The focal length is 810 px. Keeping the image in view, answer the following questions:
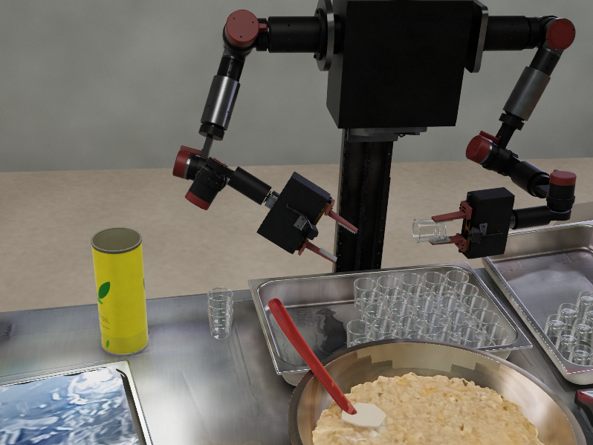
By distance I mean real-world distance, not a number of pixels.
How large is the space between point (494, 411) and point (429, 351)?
0.163 metres

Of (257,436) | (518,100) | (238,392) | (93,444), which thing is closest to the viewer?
(93,444)

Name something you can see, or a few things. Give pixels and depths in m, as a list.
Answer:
- yellow cylindrical canister (126,316): 1.551 m

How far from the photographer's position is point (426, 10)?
1.851 m

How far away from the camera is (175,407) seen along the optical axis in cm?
146.4

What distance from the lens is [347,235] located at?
7.954 ft

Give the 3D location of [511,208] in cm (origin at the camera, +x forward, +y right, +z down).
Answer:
(169.9, 44.8, -2.9)

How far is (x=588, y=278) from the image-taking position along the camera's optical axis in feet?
6.193

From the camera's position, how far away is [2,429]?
132.0 centimetres

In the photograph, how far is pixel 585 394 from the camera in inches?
58.29

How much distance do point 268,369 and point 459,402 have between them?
39.5cm

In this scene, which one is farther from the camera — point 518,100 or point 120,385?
point 518,100

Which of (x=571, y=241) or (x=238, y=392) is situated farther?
(x=571, y=241)

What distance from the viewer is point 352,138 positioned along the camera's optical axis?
2.205 metres

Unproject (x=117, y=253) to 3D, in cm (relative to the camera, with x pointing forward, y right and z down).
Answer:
(148.3, -33.0, 5.8)

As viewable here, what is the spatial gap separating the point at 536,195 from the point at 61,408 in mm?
1120

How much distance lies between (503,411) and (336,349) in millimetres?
397

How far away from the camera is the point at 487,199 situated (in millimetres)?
1668
